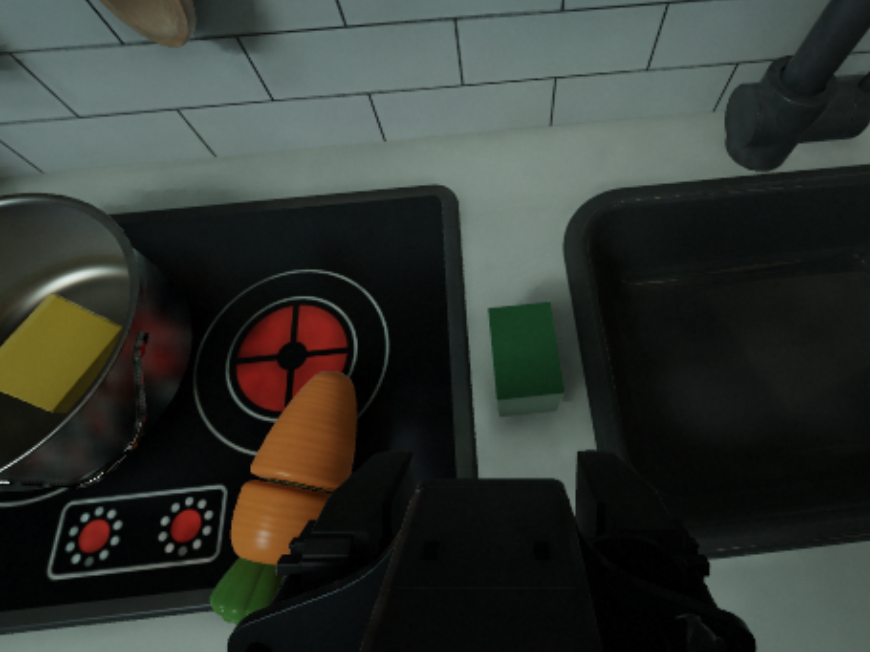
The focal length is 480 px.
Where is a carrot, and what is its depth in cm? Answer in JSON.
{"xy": [326, 410], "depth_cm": 18.5}
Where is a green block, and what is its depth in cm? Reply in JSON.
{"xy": [532, 324], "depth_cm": 19.5}
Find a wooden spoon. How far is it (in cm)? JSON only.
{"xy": [152, 6], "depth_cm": 18.0}
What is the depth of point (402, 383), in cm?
21.9
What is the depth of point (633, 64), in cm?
25.0
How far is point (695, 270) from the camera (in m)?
0.308
